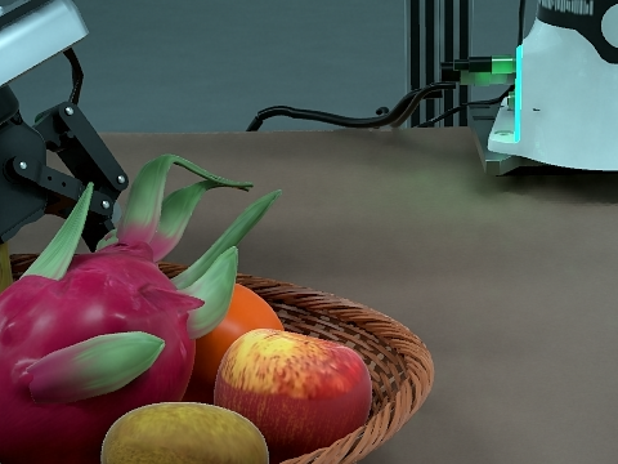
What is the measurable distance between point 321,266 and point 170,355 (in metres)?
0.35

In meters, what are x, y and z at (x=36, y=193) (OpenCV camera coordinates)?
(-0.145, -0.020, 0.802)

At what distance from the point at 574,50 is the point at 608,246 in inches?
6.36

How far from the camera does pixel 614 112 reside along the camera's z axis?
1123 mm

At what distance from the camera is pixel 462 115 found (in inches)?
72.90

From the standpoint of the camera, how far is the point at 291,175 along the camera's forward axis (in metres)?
1.24

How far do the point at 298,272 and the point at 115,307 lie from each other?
1.173 ft

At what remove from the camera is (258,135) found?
1.36 metres

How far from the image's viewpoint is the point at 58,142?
0.83 m

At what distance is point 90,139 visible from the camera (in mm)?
832

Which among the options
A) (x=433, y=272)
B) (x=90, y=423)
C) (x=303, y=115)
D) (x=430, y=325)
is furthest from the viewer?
(x=303, y=115)

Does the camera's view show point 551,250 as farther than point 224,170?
No

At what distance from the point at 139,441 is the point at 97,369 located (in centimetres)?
3.9

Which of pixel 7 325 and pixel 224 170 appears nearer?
pixel 7 325

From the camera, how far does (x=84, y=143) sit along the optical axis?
32.62 inches

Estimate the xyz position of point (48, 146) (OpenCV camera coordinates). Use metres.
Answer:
(-0.143, -0.047, 0.830)

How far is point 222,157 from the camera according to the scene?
1.30 m
